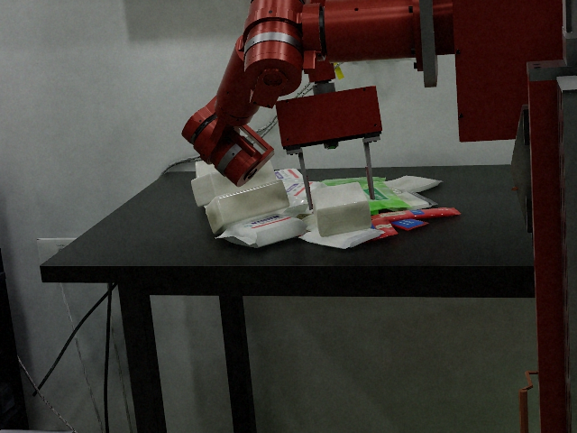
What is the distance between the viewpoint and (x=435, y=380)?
8.291ft

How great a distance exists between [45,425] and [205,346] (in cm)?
45.7

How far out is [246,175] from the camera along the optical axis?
1.854 m

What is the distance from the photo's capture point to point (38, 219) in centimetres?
265.7

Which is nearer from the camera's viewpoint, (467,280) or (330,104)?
(467,280)

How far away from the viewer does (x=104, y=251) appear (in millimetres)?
2039

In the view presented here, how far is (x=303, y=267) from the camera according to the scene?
6.151 ft

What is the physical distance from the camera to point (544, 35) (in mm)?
1464

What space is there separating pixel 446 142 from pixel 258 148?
0.382 meters

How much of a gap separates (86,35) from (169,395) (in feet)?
2.634

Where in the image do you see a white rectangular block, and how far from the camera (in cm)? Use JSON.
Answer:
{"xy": [228, 209], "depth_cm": 200.3}

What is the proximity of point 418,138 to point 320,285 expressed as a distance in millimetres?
551

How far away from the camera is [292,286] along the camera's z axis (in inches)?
77.15

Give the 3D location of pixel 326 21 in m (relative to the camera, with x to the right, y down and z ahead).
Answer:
(0.048, -0.246, 1.542)

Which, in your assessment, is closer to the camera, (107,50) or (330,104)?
(330,104)

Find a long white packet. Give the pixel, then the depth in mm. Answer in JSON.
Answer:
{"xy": [352, 237], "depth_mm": 1934}

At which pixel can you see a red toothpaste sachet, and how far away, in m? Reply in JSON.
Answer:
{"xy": [393, 215], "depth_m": 2.046}

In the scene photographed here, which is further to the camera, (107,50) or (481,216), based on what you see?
(107,50)

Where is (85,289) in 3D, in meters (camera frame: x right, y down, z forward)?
(-0.444, 0.159, 2.677)

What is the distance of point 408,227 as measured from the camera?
2001 millimetres
